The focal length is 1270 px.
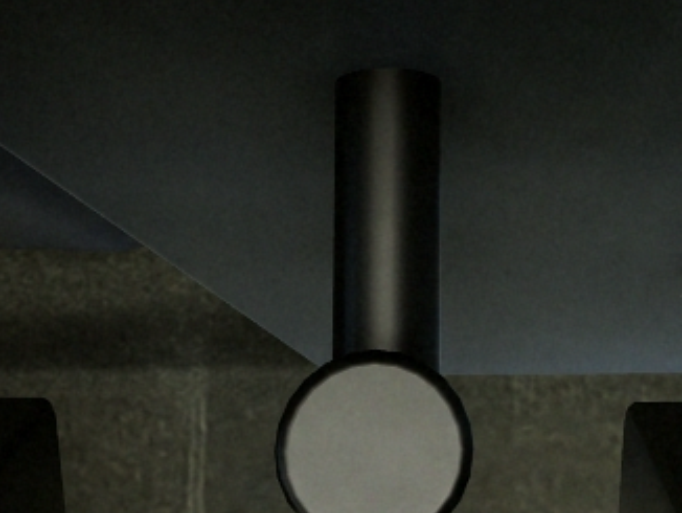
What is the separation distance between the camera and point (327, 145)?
0.427ft

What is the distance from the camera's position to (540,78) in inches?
4.16

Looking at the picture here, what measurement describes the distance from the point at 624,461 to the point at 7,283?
2.058 feet

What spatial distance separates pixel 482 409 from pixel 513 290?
410 mm

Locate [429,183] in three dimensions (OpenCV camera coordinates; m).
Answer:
(0.007, -0.006, 0.103)

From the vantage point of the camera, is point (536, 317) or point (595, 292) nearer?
point (595, 292)

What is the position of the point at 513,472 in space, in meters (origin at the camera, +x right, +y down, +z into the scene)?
(0.090, 0.112, 0.653)

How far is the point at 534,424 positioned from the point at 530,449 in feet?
0.043

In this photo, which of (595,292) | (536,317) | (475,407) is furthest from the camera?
(475,407)

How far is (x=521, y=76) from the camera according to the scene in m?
0.105

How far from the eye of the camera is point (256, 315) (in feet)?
1.017

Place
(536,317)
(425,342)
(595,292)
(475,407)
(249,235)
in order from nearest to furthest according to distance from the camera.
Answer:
(425,342), (249,235), (595,292), (536,317), (475,407)

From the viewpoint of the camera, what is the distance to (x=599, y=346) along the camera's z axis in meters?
0.420

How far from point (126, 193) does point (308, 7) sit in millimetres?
72

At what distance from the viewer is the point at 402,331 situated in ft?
0.328

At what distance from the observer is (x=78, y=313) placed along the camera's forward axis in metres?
0.680

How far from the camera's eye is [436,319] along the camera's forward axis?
0.102m

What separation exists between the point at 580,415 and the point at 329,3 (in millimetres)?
590

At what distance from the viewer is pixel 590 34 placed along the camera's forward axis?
0.308ft

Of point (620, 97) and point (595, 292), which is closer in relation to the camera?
point (620, 97)

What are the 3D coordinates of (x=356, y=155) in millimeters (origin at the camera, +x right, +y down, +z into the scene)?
(1, -8, 103)

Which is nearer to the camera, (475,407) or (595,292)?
(595,292)
